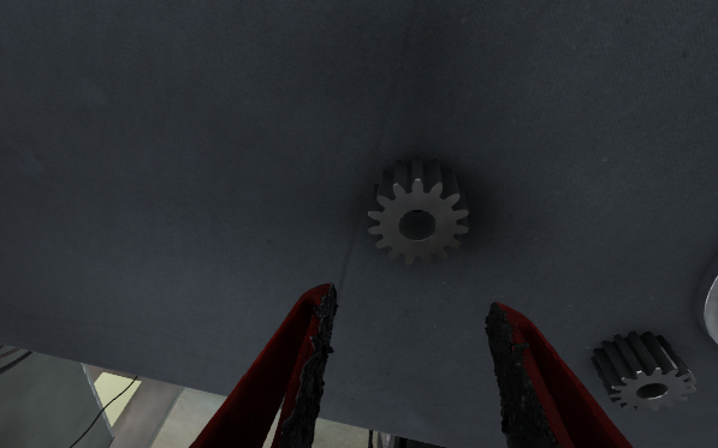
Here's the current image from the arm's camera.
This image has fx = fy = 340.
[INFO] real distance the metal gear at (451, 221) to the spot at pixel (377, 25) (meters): 0.078
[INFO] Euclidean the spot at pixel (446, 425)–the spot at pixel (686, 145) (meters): 0.247
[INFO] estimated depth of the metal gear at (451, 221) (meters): 0.135
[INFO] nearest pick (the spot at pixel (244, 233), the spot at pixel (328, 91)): spot at pixel (328, 91)
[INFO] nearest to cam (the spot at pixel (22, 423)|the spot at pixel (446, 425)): spot at pixel (446, 425)
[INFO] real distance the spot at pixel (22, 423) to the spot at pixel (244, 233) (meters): 1.410
